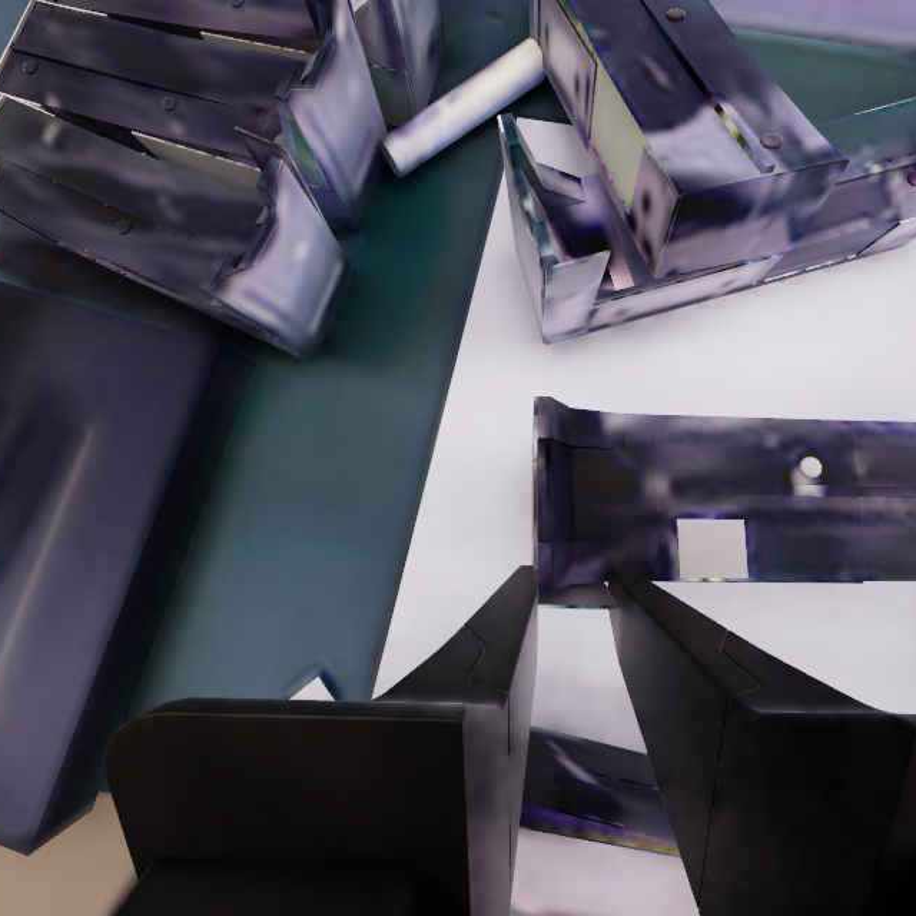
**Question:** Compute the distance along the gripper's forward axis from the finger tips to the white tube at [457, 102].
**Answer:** approximately 11.4 cm

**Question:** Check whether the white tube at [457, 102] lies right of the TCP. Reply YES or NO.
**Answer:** NO

